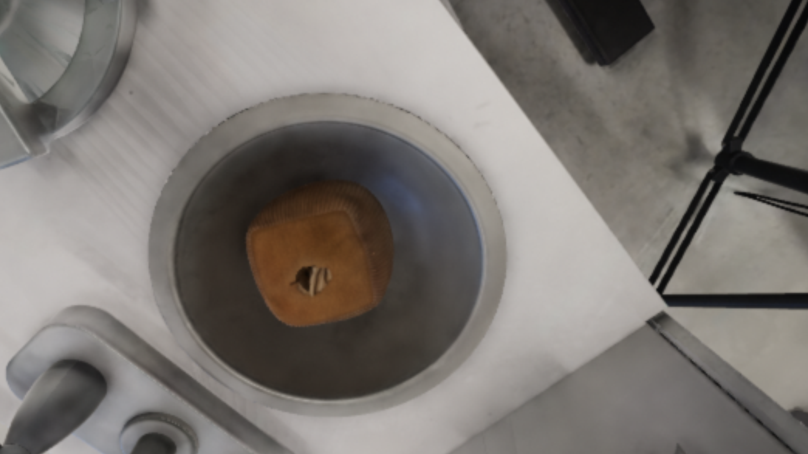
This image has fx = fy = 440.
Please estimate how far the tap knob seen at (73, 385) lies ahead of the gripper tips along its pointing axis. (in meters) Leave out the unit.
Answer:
0.101
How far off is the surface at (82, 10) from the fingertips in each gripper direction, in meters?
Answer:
0.097 to the left, 0.088 up, 0.118 forward
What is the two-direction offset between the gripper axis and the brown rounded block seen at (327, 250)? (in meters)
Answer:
0.010 to the left, 0.011 down
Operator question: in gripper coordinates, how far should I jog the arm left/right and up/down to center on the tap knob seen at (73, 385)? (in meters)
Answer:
0.121 to the left, 0.063 down
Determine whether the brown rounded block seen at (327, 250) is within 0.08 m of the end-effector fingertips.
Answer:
no
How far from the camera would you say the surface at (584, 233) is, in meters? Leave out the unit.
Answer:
0.204
